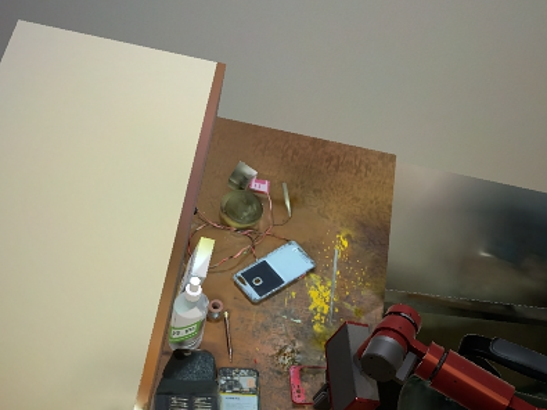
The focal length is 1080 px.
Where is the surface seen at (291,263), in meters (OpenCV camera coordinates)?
(0.034, 0.112, 2.063)

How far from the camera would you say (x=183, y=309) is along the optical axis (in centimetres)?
180.7

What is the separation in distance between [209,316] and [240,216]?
0.215m

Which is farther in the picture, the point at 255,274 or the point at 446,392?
the point at 255,274

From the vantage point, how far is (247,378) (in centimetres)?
189.1

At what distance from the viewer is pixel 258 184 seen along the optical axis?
84.81 inches

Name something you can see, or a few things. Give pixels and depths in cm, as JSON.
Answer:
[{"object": "clear spray bottle", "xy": [191, 317], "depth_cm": 181.0}, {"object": "phone back cover", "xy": [281, 268], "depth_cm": 205.3}, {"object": "olive-yellow round container", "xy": [238, 216], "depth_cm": 206.9}, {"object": "opened black phone", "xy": [231, 396], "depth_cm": 186.4}]

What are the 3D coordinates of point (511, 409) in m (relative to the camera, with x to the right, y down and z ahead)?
(0.353, 0.303, 1.606)

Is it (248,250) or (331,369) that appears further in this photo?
(248,250)

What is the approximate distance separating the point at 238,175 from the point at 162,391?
1.650ft

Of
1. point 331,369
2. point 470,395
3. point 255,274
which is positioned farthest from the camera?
point 255,274

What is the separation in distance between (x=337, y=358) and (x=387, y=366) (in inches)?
8.97

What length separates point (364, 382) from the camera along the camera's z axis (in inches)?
68.79

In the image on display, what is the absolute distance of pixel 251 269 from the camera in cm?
203.7

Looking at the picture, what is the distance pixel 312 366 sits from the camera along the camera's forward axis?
6.310 feet

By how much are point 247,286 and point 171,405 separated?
0.288 metres

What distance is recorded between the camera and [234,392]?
1.871 m

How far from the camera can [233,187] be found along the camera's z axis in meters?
2.156
